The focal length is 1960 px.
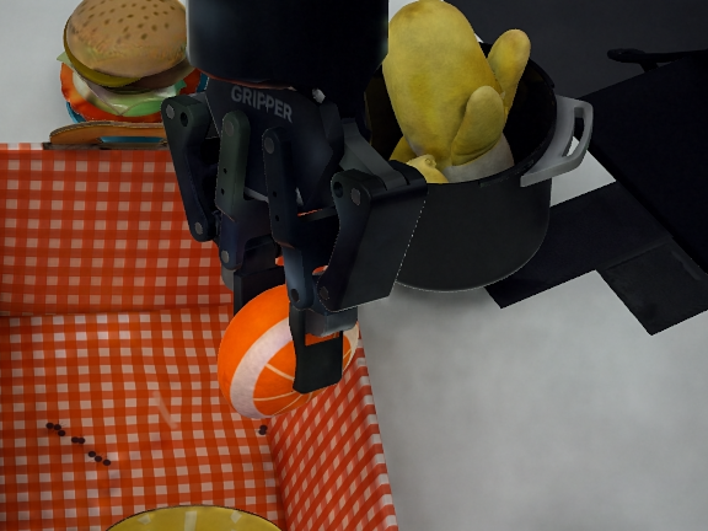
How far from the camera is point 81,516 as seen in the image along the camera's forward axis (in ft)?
2.885

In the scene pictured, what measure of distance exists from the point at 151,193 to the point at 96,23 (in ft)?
0.498

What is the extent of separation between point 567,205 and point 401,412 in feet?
0.564

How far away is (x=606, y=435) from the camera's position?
949 mm

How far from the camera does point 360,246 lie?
0.694 meters

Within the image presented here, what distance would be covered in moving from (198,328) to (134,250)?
5.1cm

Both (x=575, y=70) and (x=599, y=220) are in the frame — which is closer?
(x=599, y=220)

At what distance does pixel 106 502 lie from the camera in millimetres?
887

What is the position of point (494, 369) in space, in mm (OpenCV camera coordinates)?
(70, 52, 975)

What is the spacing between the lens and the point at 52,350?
945 millimetres

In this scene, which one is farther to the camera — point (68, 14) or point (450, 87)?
point (68, 14)

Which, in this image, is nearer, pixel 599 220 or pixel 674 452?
pixel 674 452

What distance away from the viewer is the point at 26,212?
0.928 metres

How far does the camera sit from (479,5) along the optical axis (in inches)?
93.66

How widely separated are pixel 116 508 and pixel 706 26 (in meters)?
1.623

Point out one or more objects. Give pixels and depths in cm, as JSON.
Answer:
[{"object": "plush orange", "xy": [245, 384], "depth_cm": 74.9}]

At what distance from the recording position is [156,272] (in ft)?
3.147

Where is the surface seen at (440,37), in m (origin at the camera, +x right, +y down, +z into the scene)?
(0.043, -0.112, 0.963)
